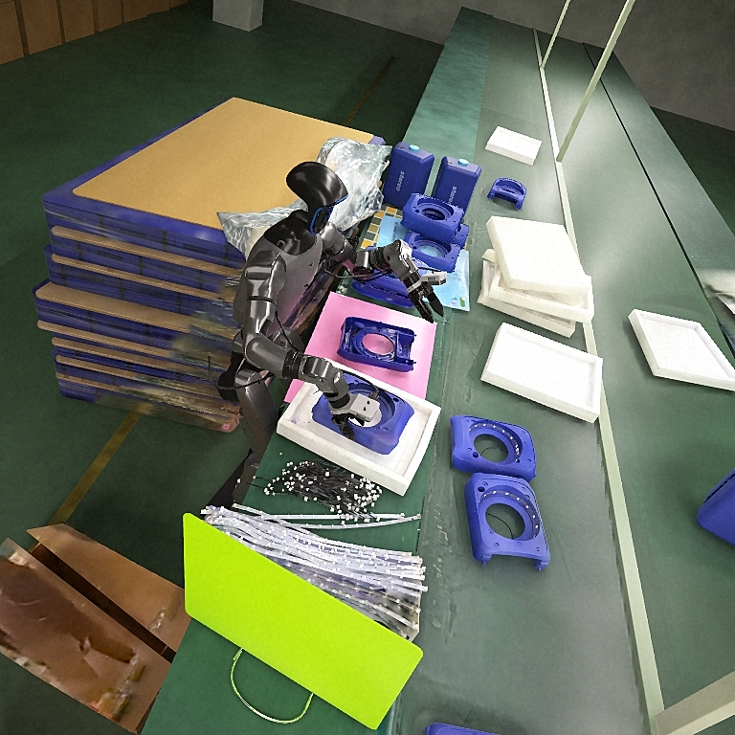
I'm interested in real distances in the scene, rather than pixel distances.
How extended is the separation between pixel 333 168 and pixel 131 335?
0.937 meters

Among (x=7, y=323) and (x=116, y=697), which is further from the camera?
(x=7, y=323)

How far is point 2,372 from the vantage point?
2249mm

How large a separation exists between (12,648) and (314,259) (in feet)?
3.774

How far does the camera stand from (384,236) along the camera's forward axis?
2.211 metres

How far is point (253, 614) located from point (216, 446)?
1.365m

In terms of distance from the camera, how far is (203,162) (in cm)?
199.5

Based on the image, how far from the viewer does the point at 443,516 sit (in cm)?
133.1

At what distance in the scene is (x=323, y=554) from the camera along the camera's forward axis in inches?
45.60

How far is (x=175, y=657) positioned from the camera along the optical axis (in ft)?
3.208

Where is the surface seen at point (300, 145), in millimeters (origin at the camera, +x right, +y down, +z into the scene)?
(-270, -901, 2282)

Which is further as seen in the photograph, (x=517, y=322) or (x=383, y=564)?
(x=517, y=322)

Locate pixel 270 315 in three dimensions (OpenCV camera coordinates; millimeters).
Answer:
(-218, -117, 1262)

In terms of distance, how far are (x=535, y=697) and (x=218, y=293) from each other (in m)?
1.364

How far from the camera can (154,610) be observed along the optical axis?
136.1 centimetres

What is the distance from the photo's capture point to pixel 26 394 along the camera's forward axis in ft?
7.207

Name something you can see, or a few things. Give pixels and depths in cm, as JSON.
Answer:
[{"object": "lime green panel", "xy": [322, 638], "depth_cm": 85.4}, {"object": "stacked white tray", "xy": [518, 249], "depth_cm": 198.0}, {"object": "foam tray", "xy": [526, 357], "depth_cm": 181.1}, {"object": "blue housing", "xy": [379, 436], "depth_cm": 134.3}]

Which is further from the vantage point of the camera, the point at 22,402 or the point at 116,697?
the point at 22,402
